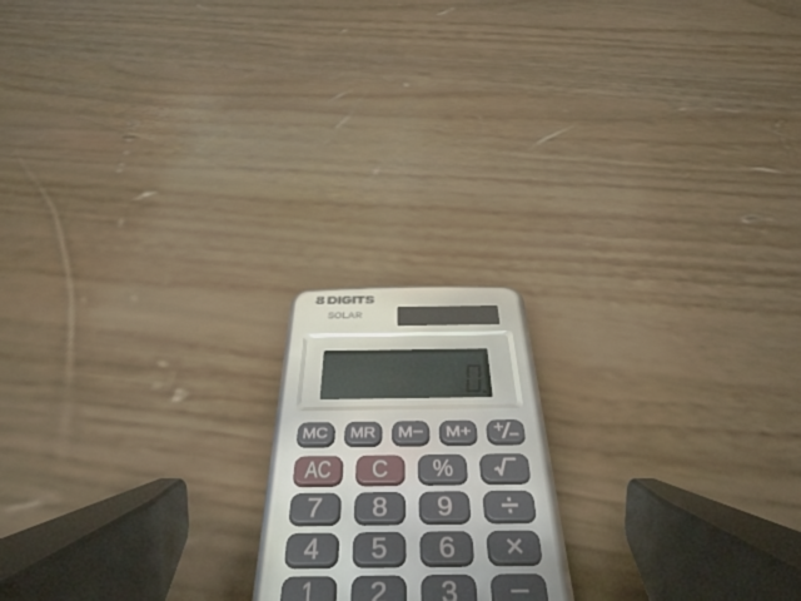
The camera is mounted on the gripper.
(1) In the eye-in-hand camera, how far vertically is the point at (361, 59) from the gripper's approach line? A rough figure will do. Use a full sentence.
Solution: In tool coordinates, the vertical delta from the gripper's pointing axis to the point at (361, 59) is 10cm up.
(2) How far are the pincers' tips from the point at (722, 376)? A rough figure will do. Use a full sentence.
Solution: The separation between the fingertips and the point at (722, 376) measures 9cm.
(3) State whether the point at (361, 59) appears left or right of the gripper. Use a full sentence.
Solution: To center on the point at (361, 59), the arm must translate left.
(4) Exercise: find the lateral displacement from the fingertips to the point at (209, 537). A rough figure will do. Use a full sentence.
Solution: The off-center distance of the point at (209, 537) from the gripper centerline is 4cm to the left.
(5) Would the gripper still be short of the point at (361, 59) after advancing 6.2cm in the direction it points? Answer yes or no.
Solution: yes
